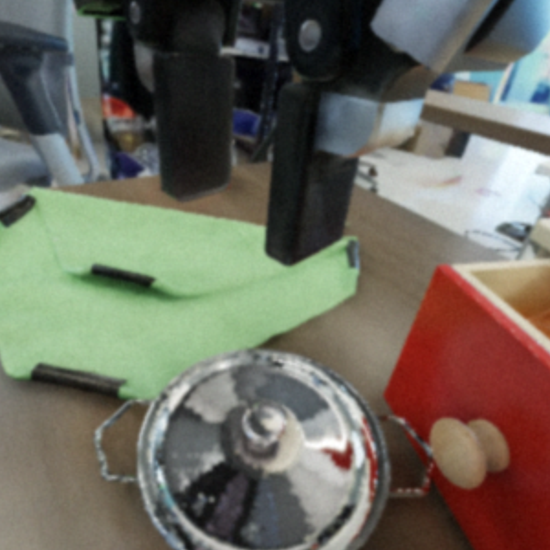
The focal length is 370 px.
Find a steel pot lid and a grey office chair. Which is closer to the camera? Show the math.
Steel pot lid: pixel (242, 450), depth ~ 14.8 cm
Grey office chair: pixel (8, 19), depth ~ 89.5 cm
Compare the depths: 14.8 < 89.5
Closer: steel pot lid
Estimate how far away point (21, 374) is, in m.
0.196
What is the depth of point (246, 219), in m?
0.394
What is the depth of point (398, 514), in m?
0.165
